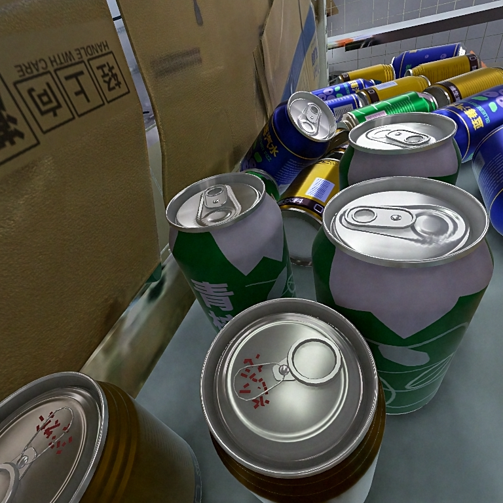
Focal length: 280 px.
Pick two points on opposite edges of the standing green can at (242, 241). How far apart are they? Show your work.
Physical span ~ 5.9 cm
Edges: (181, 269), (283, 223)
Apparent span = sqrt((283 - 181)**2 + (269 - 223)**2) = 112 px
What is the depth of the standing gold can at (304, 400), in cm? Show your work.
Physical span ~ 6.0 cm
Edges: (200, 400), (384, 400)
Apparent span = 384 - 200 = 184 px
Depth = focal length * physical span / apparent span = 280 * 6.0 / 184 = 9.1 cm
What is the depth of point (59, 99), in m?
0.130
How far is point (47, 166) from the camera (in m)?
0.129
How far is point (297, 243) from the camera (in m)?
0.240
